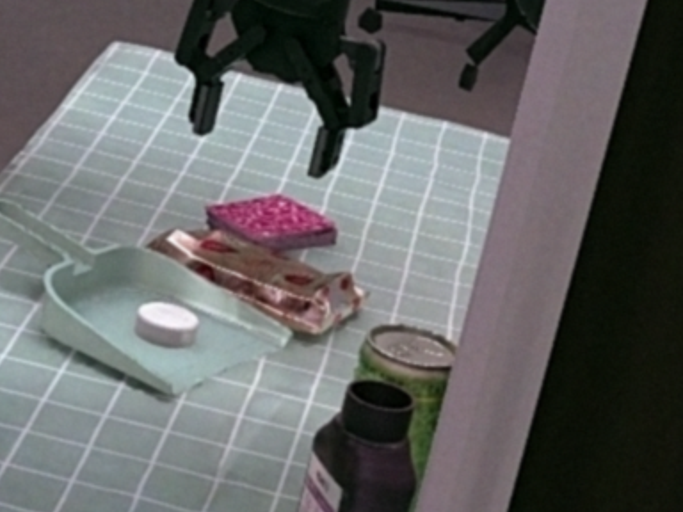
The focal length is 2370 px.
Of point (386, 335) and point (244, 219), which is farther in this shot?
point (244, 219)

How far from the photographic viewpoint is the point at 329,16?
5.251 ft

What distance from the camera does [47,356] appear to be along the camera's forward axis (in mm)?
1512

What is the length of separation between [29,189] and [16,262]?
0.15 metres

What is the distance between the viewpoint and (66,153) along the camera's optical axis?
187.9cm

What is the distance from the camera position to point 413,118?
2.16 metres

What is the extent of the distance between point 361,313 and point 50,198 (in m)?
0.26

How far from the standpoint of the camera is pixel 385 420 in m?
1.15

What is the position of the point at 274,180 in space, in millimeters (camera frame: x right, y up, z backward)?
(-54, 62, -1933)

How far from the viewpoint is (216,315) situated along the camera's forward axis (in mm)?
1626

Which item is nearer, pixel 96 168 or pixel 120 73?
pixel 96 168

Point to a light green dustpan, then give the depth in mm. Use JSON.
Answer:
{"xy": [75, 303], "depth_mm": 1590}

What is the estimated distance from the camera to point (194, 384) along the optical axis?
1.52 metres

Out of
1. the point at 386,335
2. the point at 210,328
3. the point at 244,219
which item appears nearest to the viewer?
the point at 386,335

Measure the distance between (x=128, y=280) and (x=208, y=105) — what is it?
13.6 centimetres

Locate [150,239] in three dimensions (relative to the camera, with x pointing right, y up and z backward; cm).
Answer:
(-14.0, 1.2, -174.5)

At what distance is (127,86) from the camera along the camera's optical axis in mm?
2080

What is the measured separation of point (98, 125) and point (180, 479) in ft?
2.06
